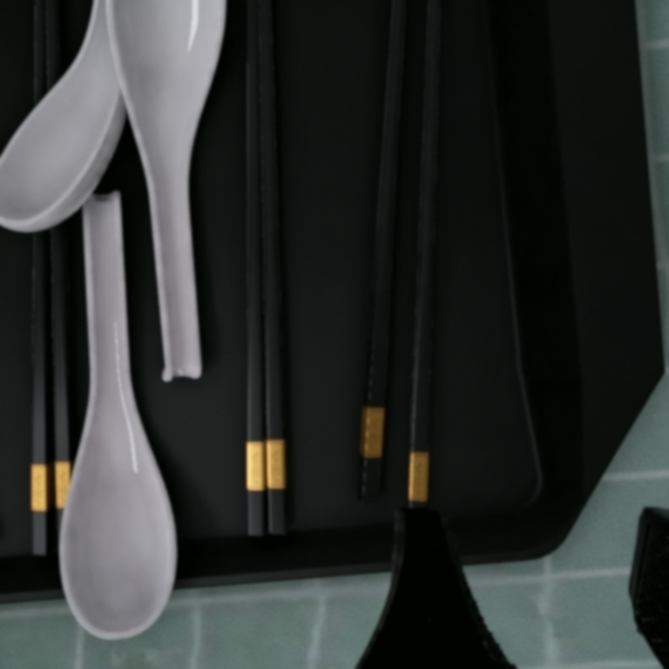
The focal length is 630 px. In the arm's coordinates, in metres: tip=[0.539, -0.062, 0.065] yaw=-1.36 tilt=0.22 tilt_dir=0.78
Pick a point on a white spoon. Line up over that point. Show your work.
White spoon: pixel (184, 42)
Where the gripper would land: (458, 426)
Gap right in the picture ≈ -0.104 m
Gap up in the picture ≈ 0.134 m
Picture right, in the arm's axes = (cos(yaw), sin(yaw)) = (cos(-1.36), sin(-1.36)) = (0.209, -0.978)
Picture up, in the arm's axes = (-sin(yaw), cos(yaw)) = (0.978, 0.209)
Move = gap right * picture right + gap up * picture up = -0.104 * (0.209, -0.978) + 0.134 * (0.978, 0.209) = (0.109, 0.130) m
Target = tip + move = (0.539, -0.062) + (0.109, 0.130) = (0.648, 0.068) m
Distance to move = sqrt(0.109^2 + 0.130^2) = 0.170 m
Lined up already (within 0.02 m)? 0.170 >= 0.02, so no
